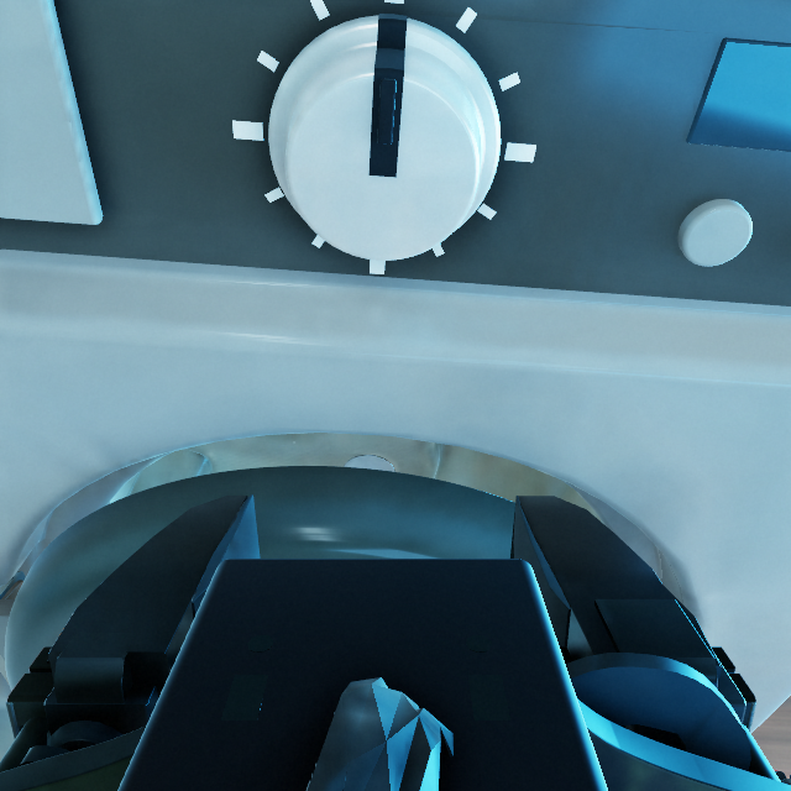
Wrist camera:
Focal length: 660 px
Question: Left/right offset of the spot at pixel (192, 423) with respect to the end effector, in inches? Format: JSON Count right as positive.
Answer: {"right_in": -2.1}

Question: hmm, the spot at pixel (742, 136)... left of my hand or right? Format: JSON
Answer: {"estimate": "right"}

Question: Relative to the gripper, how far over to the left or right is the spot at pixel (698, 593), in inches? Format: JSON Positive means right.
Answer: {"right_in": 4.3}

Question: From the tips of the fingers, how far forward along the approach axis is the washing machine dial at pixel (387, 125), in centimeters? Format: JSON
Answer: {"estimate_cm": 1.9}

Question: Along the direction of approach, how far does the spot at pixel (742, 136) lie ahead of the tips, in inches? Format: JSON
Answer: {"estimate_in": 1.5}

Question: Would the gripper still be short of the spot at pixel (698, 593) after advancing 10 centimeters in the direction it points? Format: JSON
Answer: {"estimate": false}

